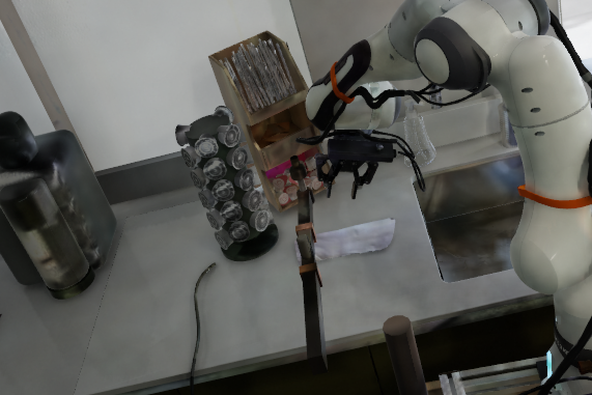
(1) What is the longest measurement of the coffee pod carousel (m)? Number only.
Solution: 0.36
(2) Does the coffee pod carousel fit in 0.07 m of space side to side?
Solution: no
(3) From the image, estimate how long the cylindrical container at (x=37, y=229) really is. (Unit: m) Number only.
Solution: 0.28
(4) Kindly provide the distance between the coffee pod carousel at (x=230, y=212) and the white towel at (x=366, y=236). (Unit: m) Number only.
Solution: 0.32
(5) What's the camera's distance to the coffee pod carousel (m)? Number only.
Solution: 1.64
